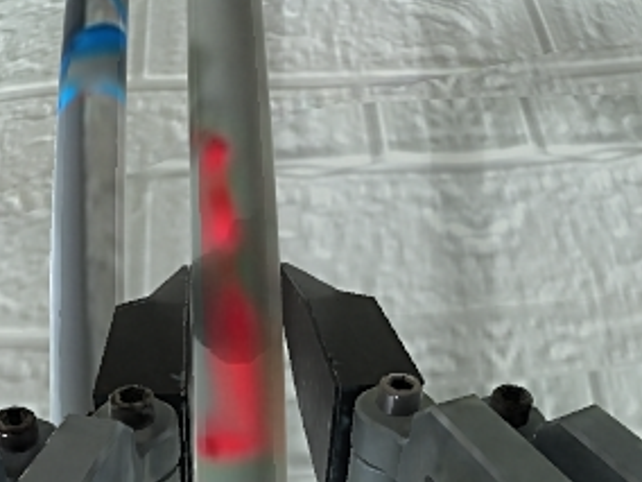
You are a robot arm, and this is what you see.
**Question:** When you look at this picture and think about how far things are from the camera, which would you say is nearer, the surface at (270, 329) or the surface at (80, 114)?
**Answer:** The surface at (270, 329).

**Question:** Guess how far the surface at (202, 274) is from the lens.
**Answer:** 12.2 centimetres.

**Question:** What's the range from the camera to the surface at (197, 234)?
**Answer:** 12.4 centimetres.

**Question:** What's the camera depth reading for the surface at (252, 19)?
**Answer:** 13.6 centimetres.

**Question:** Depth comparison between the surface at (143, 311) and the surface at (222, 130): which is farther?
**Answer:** The surface at (222, 130).

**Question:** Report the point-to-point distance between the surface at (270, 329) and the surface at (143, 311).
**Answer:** 3.3 centimetres.

